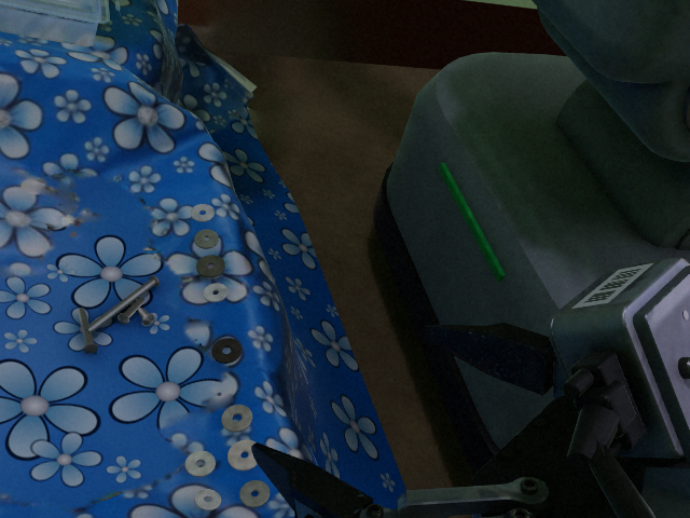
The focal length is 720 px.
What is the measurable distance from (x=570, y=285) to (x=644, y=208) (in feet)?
0.352

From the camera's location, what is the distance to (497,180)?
2.194 feet

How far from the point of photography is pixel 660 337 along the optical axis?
174mm

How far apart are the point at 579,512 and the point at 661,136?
0.390 m

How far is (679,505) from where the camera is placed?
180 millimetres

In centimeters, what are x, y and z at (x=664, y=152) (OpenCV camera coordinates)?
(23.9, -7.9, 53.9)

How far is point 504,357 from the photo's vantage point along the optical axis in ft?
0.983

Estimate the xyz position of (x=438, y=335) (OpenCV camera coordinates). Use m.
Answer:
(0.042, 0.034, 0.322)

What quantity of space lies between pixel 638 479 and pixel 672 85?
1.177ft

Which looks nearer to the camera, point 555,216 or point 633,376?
point 633,376

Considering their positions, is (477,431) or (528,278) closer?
(528,278)

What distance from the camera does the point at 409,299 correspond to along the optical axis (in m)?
0.793

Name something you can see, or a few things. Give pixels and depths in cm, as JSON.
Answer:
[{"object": "long metal fastener", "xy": [135, 296], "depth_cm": 46.7}, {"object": "light grey washer", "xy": [248, 419], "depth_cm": 41.7}]

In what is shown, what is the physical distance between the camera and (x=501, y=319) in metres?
0.622

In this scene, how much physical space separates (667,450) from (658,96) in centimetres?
37.9

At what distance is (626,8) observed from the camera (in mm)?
445

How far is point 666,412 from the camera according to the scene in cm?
17.7

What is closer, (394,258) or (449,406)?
(449,406)
